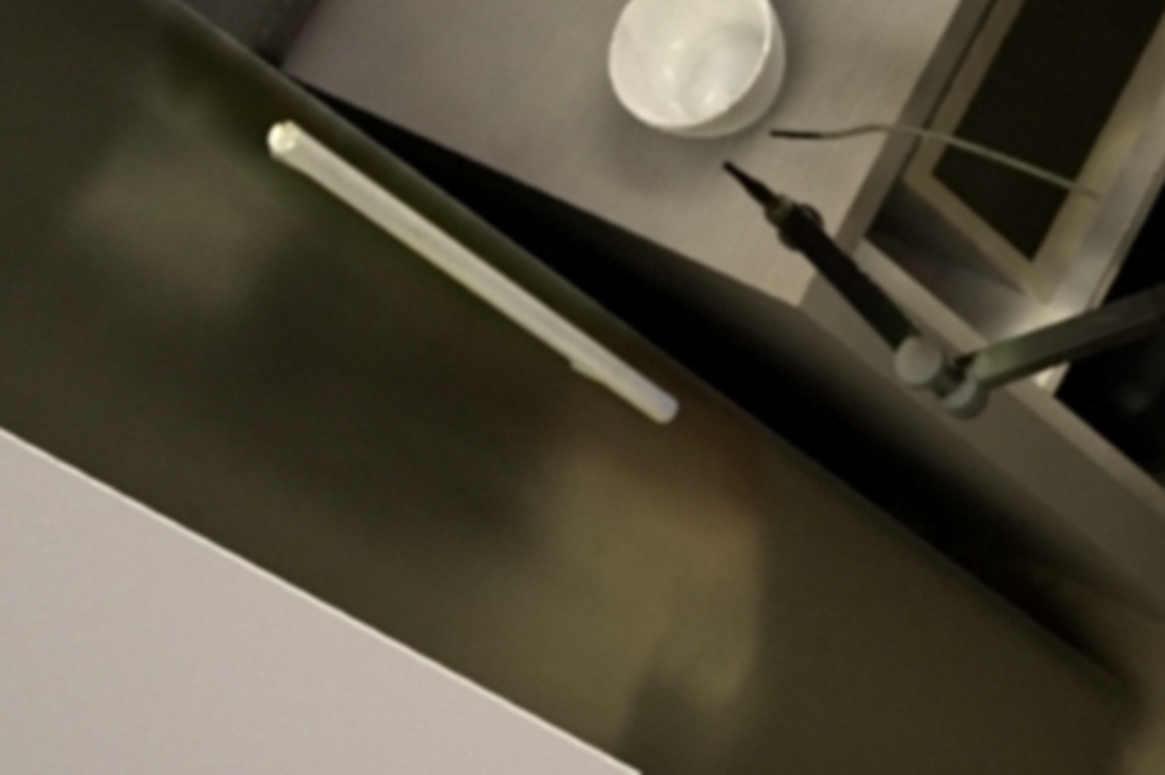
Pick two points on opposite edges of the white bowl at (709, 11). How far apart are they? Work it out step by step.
Actual span ≈ 13.3 cm
Edges: (609, 48), (784, 48)
Apparent span = 784 - 609 = 175 px
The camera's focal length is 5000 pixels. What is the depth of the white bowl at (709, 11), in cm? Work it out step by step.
Depth = focal length · actual span / apparent span = 5000 · 13.3 / 175 = 380.0 cm
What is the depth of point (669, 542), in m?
3.635
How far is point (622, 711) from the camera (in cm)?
364.9
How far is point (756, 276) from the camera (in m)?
3.605
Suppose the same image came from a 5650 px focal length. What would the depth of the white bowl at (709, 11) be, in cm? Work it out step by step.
Depth = focal length · actual span / apparent span = 5650 · 13.3 / 175 = 429.4 cm
